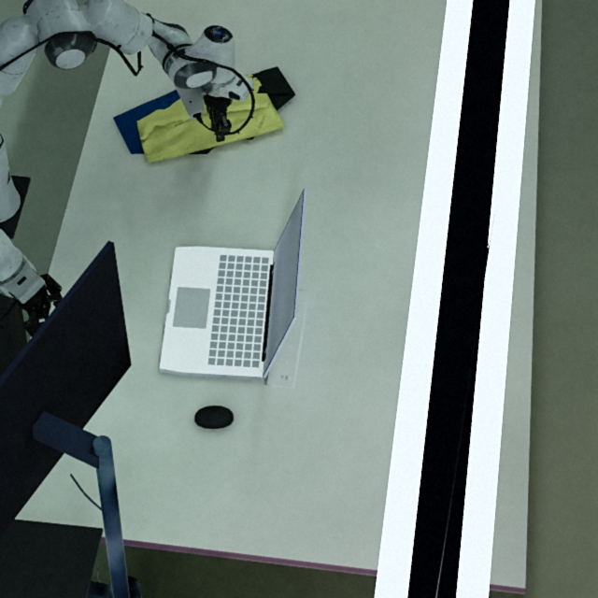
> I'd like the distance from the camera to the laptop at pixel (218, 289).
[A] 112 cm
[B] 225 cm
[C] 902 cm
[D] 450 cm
D
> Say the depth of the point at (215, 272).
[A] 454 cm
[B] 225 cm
A
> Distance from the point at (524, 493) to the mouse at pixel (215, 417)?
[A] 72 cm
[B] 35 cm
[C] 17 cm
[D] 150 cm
A
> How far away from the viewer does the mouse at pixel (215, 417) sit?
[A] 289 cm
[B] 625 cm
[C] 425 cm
C
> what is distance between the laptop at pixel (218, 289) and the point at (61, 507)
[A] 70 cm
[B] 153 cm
A
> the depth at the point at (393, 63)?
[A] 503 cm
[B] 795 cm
A
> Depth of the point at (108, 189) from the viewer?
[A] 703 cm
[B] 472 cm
B
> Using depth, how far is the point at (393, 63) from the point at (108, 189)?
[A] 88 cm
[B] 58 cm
A
